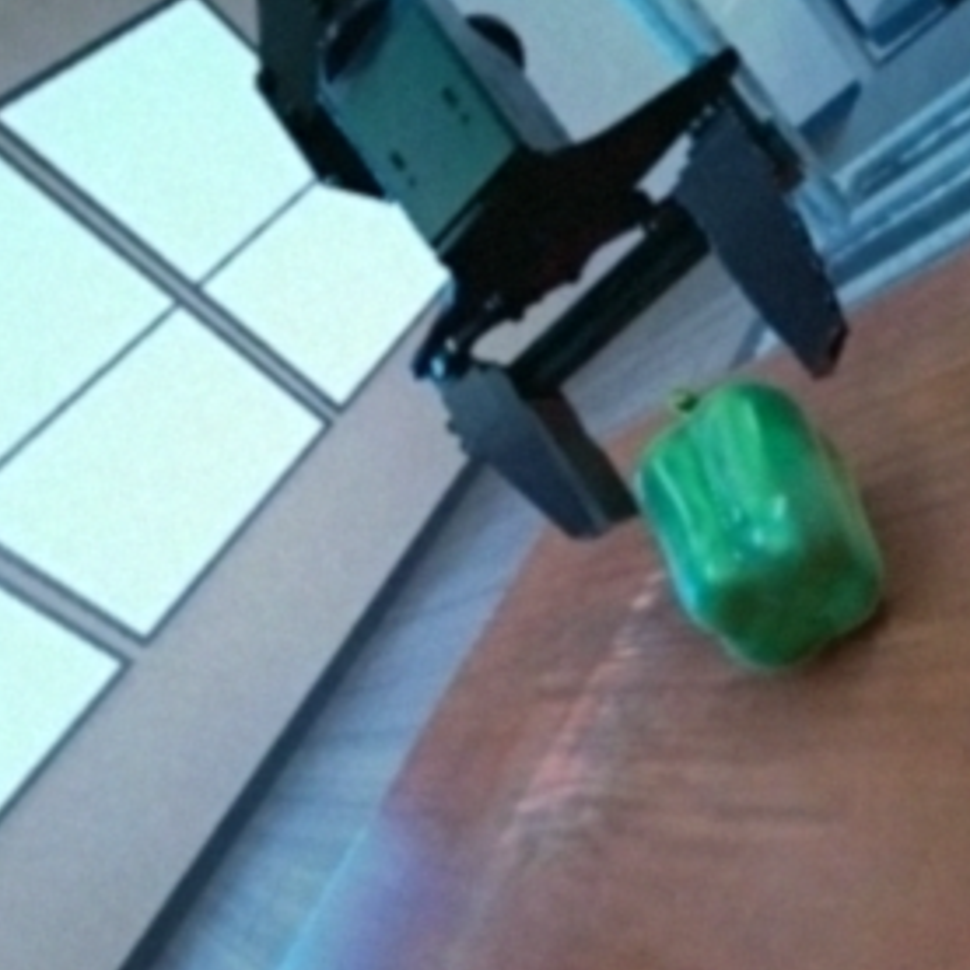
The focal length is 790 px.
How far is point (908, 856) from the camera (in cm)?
12.2
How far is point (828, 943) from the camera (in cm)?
12.3
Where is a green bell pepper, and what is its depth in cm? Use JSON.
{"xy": [782, 534], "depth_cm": 14.3}
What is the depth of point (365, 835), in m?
0.283
